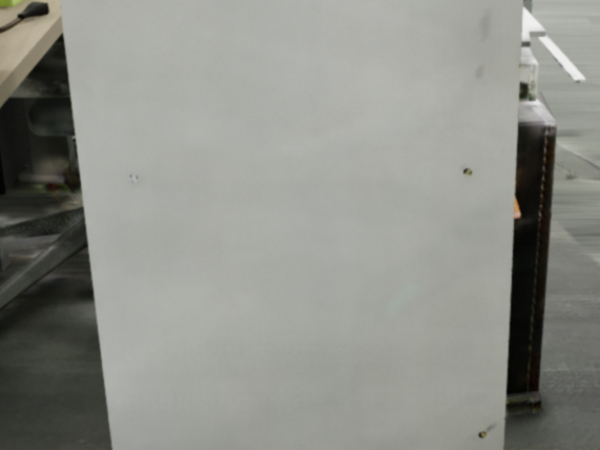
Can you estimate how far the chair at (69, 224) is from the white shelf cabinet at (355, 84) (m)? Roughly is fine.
Estimated: 1.57 m.

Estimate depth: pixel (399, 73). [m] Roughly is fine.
I'd say 0.80 m.

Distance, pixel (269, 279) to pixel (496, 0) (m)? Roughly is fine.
Looks like 0.25 m.

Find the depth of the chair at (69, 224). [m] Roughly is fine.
The camera is 2.30 m from the chair at (69, 224).

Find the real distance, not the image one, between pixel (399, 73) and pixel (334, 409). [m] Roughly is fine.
Estimated: 0.27 m.

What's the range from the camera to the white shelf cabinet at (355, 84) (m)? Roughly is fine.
That's 0.81 m.

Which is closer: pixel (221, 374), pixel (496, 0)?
Should be pixel (496, 0).

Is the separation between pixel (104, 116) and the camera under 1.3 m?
Yes.

